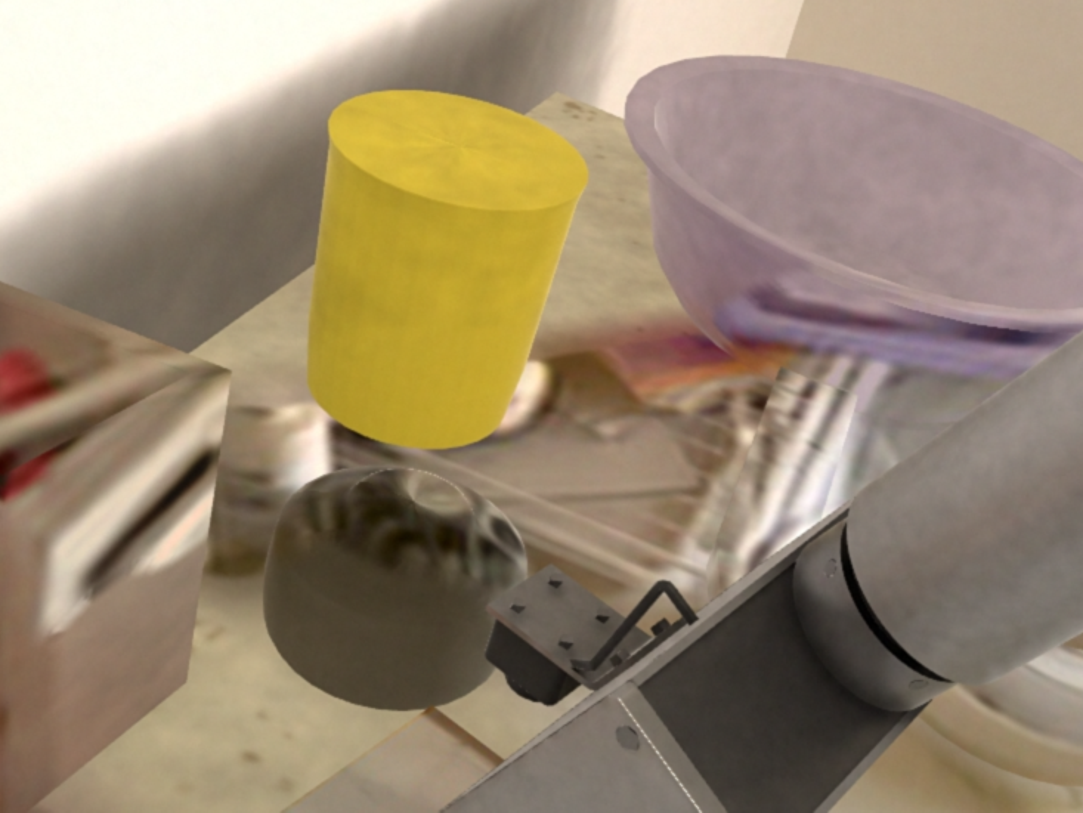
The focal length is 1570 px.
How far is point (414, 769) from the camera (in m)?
0.47
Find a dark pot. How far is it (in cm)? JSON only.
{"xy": [393, 608], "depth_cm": 51.0}
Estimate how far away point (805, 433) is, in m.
0.71
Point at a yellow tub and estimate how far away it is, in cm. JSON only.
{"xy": [451, 249], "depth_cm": 60.5}
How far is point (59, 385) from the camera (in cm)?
46.6
